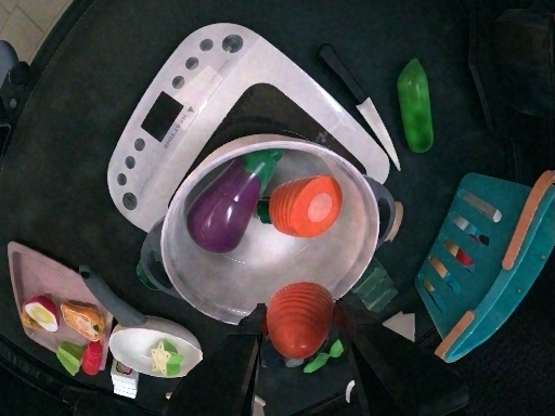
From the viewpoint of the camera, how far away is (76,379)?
0.954 feet

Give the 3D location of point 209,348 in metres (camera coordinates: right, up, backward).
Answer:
(-0.091, -0.189, -0.289)

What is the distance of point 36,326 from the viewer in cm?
18.8

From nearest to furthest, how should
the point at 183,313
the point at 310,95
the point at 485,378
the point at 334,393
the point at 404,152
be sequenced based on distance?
the point at 310,95
the point at 404,152
the point at 183,313
the point at 485,378
the point at 334,393

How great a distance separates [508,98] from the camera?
174mm

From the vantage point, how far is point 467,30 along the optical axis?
0.169 meters

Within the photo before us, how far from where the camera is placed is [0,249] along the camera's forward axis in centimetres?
16.1

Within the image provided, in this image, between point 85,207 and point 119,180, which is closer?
point 119,180

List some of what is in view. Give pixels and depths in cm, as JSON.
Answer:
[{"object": "blue basket", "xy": [518, 206], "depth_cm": 15.9}]

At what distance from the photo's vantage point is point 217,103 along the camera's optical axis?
0.452ft

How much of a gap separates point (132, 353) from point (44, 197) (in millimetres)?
226

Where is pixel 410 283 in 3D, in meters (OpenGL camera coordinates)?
(0.196, -0.111, -0.319)

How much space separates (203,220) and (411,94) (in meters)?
0.187

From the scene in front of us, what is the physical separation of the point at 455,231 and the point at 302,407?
559mm

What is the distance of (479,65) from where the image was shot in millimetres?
161

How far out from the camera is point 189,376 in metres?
0.062

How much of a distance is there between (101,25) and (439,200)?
38.2 cm

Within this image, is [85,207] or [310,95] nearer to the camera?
[310,95]
